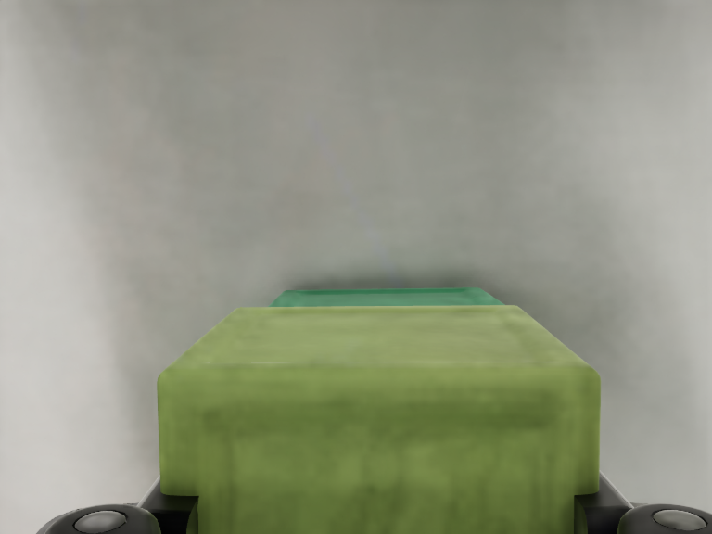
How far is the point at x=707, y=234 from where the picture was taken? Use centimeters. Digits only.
20.7

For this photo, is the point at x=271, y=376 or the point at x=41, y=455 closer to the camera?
point at x=271, y=376

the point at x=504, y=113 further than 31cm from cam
no

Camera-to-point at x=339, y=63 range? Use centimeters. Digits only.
20.5

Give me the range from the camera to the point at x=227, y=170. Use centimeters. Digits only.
20.8

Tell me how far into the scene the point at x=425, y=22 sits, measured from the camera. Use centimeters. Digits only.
20.4

